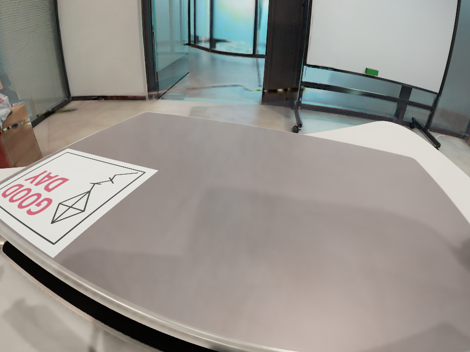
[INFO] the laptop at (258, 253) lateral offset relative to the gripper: Right 9 mm
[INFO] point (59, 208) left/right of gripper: Left
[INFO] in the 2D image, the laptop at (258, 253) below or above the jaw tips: Above
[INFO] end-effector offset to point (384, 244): Right 75 mm, up 26 mm, forward 17 mm
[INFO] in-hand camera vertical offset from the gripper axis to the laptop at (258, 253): Up 30 mm
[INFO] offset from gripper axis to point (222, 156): Left 6 mm, up 55 mm
